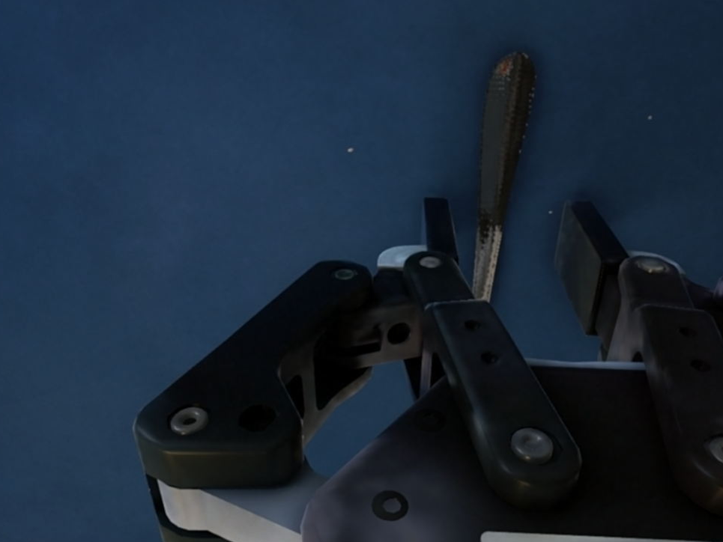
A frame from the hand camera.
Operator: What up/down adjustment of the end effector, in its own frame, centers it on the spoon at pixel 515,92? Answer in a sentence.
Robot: That's 1.5 inches up, gripper frame.
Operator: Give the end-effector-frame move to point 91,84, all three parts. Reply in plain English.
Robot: Roughly 4.6 inches to the left, 1.5 inches up and 0.3 inches forward.
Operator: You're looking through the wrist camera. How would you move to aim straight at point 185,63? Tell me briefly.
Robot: About 3.5 inches to the left and 1.7 inches up.
